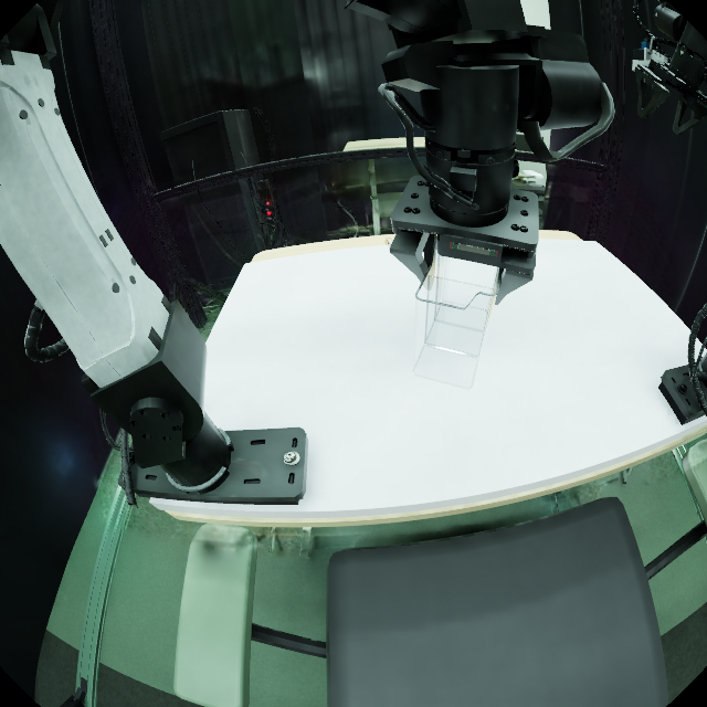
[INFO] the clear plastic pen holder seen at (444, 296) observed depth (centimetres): 27.3
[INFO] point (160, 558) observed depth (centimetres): 75.8
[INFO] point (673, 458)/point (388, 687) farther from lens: point (673, 458)
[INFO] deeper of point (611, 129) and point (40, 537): point (611, 129)
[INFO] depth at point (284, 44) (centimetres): 117.1
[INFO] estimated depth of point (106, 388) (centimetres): 15.1
